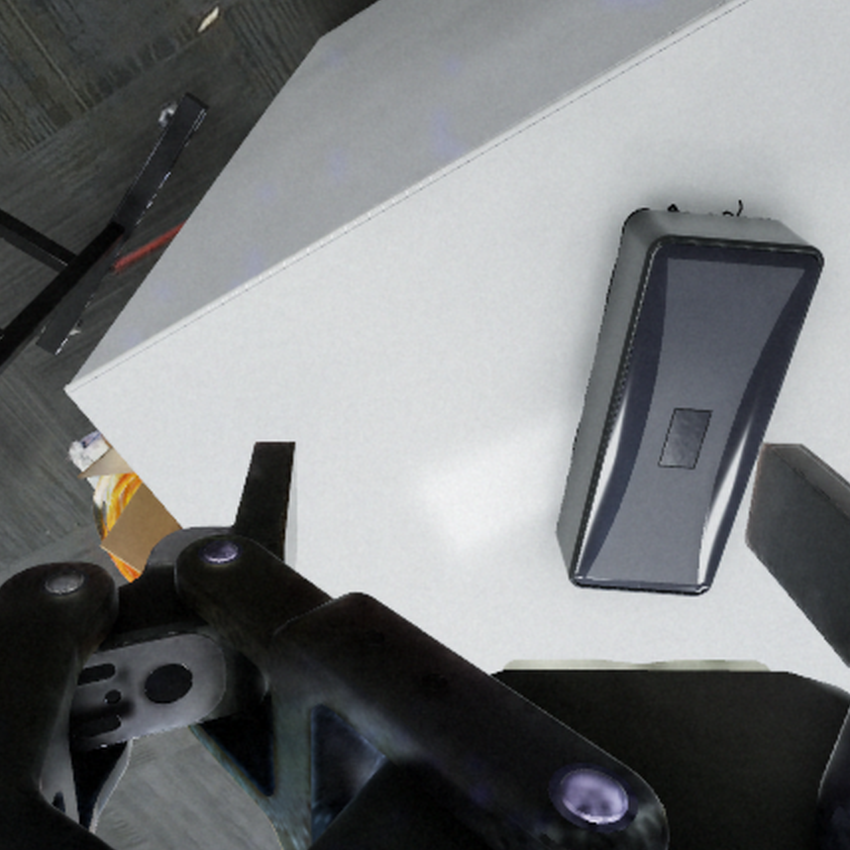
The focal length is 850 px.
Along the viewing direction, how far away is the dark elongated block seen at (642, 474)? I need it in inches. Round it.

I'd estimate 10 in.

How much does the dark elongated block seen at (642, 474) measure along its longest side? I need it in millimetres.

Around 124 mm, longest side.

